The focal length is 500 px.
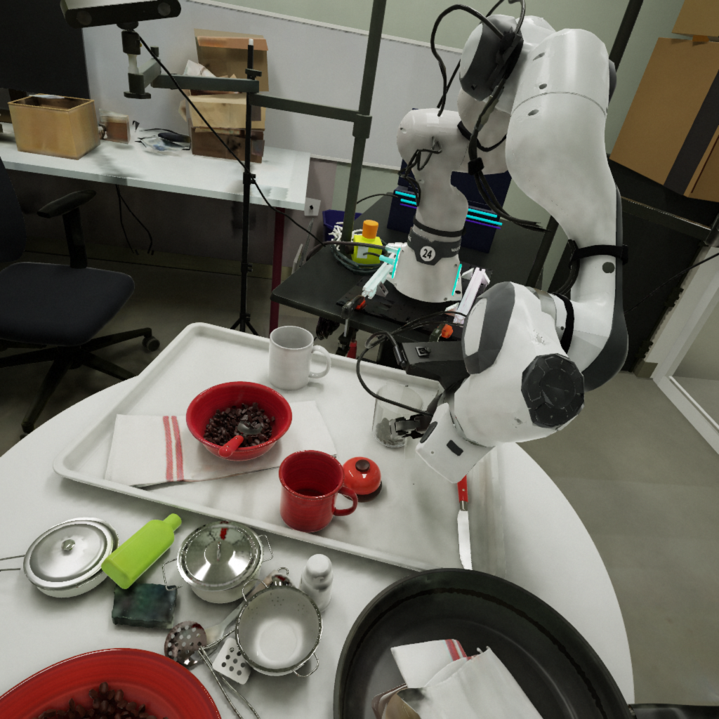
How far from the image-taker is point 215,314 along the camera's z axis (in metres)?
2.534

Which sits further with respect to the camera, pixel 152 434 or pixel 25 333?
pixel 25 333

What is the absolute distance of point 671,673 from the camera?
4.497ft

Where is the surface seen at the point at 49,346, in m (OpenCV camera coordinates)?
(-1.311, -0.055, 2.127)

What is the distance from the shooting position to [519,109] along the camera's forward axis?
0.593 m

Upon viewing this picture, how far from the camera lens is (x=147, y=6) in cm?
78.6

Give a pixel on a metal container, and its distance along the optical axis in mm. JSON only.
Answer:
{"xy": [277, 628], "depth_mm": 589}

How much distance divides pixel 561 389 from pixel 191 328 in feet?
2.573

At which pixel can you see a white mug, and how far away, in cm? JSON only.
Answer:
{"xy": [300, 341], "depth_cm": 98.4}

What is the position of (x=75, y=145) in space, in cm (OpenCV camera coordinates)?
(-106.2, -80.0, 188.1)

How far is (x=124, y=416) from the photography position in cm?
80.7

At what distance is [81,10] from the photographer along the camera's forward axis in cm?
75.3

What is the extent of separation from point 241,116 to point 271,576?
1.955 meters

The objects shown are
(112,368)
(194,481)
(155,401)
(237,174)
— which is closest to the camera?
(194,481)

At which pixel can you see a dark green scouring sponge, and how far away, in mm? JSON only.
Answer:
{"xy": [137, 604], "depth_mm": 580}

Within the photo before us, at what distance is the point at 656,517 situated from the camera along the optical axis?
1.842 metres

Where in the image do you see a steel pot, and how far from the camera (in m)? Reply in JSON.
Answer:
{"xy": [210, 597], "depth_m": 0.600}

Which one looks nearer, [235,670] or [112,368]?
[235,670]

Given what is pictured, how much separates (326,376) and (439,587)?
489 millimetres

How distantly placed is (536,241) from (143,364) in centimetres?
162.5

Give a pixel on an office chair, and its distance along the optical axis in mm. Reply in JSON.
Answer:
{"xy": [79, 291], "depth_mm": 1779}

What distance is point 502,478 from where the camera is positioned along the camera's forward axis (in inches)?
33.88
